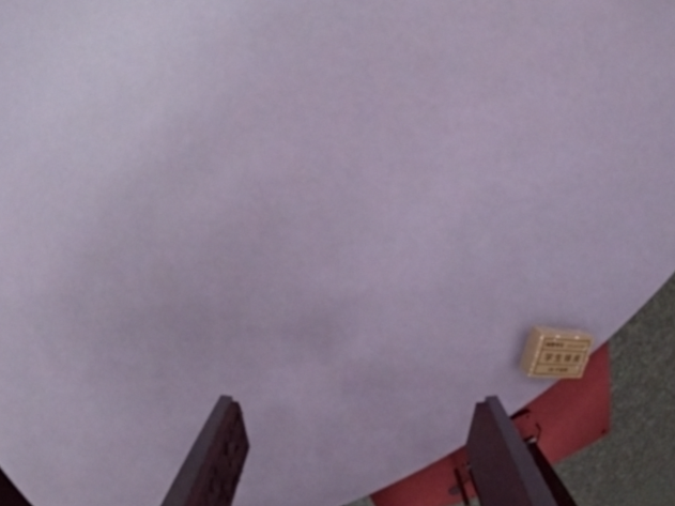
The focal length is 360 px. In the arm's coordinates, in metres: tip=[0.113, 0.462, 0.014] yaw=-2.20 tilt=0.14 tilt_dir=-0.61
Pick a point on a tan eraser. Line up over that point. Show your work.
Tan eraser: pixel (553, 353)
Spot straight below the gripper: (359, 342)
Offset right in the picture ≈ 0.089 m
Offset up in the picture ≈ -0.005 m
Picture right, in the arm's axes = (cos(yaw), sin(yaw)) = (cos(-2.20), sin(-2.20)) = (-0.589, -0.808)
Picture up, in the arm's axes = (-sin(yaw), cos(yaw)) = (0.808, -0.589)
Move = offset right · picture right + offset up · picture up = 0.089 · (-0.589, -0.808) + (-0.005) · (0.808, -0.589) = (-0.056, -0.069) m
Goal = tip + move = (0.113, 0.462) + (-0.056, -0.069) = (0.057, 0.393) m
Length of the move = √((-0.056)² + (-0.069)²) = 0.089 m
Lined up before moving (within 0.02 m)? 0.089 ≥ 0.02, so no
